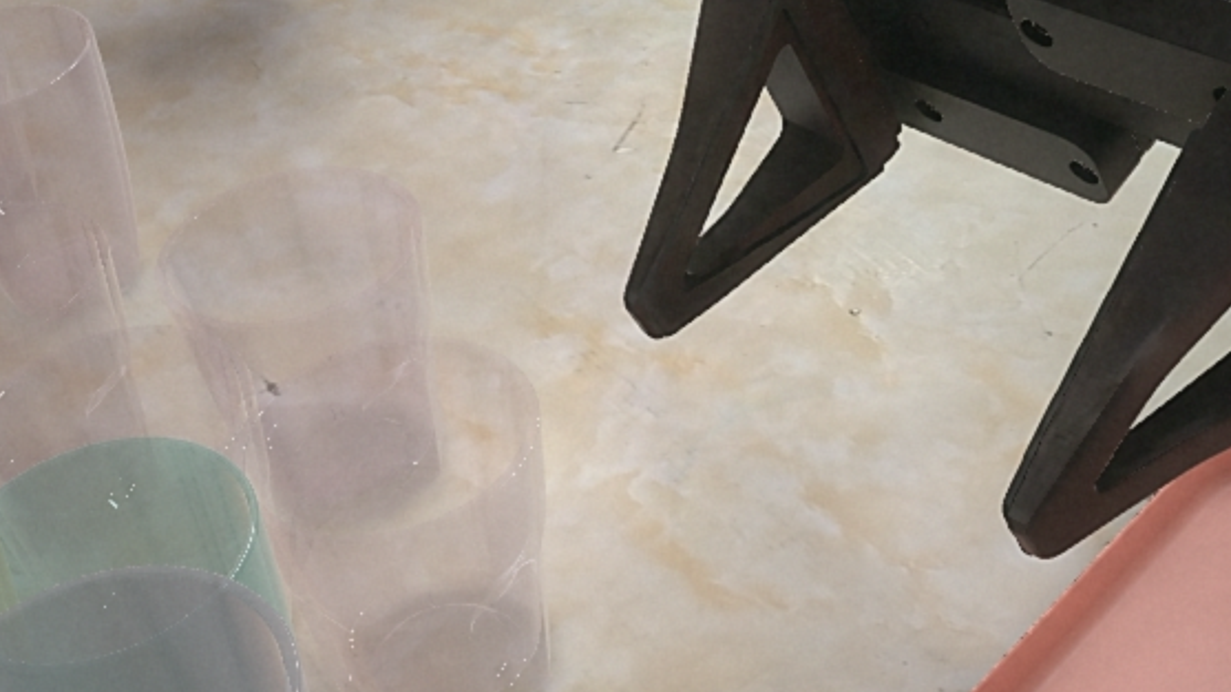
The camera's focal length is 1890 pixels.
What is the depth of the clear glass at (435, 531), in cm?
50.3
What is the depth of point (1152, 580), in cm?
54.0
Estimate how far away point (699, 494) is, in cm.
60.1
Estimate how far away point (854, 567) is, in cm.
56.7
